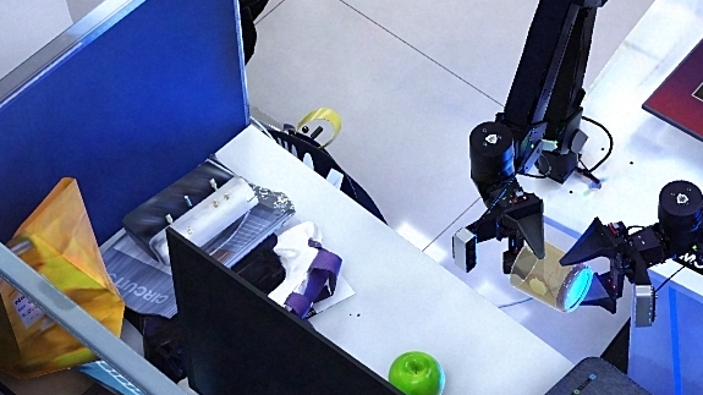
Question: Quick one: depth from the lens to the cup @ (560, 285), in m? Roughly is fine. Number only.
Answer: 4.2

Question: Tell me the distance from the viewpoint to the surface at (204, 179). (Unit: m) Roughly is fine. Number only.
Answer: 4.6

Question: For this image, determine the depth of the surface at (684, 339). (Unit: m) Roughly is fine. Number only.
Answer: 4.9

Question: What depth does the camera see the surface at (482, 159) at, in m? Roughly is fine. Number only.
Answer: 4.3

